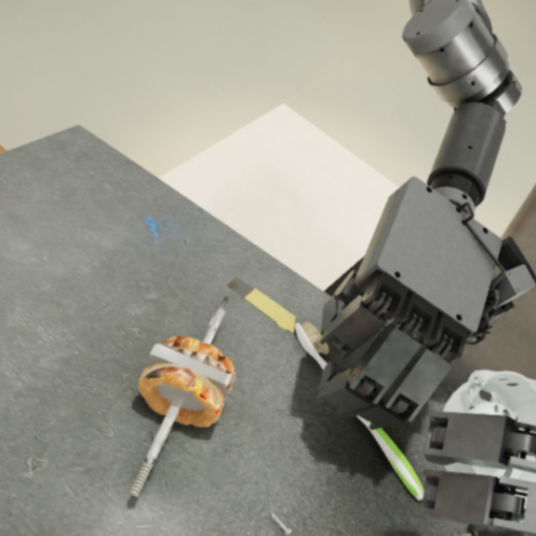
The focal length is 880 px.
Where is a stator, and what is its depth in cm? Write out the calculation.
Pixel: (213, 384)
Edges: (147, 364), (226, 396)
Size in pixels = sqrt((226 - 147)^2 + (396 - 364)^2) = 85 px
True size: about 6.8 cm
Depth = focal length * true size / size in pixels = 880 * 6.8 / 85 = 70.4 cm
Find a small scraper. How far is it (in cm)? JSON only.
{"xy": [280, 314], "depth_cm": 82.2}
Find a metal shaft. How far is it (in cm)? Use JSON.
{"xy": [180, 400], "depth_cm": 69.3}
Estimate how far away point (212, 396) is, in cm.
67.5
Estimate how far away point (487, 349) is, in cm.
108.5
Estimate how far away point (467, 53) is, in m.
0.765
